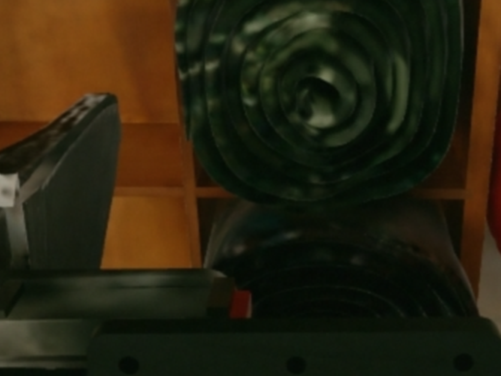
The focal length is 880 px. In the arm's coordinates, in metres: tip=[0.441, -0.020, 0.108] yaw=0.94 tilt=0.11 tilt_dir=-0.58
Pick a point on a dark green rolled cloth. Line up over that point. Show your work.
Dark green rolled cloth: pixel (370, 110)
Spot straight below the gripper: (322, 15)
Gap right in the image ≈ 0.013 m
Gap up in the image ≈ -0.003 m
Image right, in the arm's axes = (cos(yaw), sin(yaw)) = (cos(0.94), sin(0.94)) = (0.590, 0.808)
Image up, in the arm's axes = (-sin(yaw), cos(yaw)) = (-0.808, 0.590)
Move = gap right × image right + gap up × image up = 0.013 × (0.590, 0.808) + (-0.003) × (-0.808, 0.590) = (0.010, 0.009) m
New position = tip + move = (0.441, -0.020) + (0.010, 0.009) = (0.451, -0.011) m
Distance to move = √(0.010² + 0.009²) = 0.013 m
Lined up before moving (within 0.02 m)? 0.013 < 0.02, so yes
